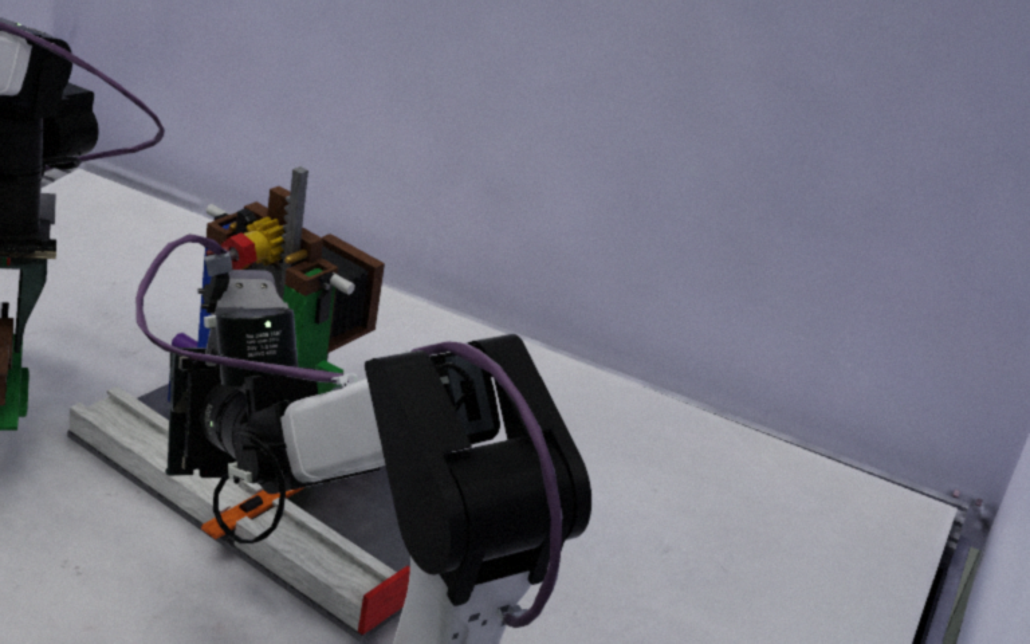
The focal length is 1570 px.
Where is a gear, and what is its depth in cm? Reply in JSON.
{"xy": [270, 240], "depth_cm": 139.2}
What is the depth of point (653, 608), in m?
1.411
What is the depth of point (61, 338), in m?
1.614
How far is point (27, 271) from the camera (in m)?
1.379
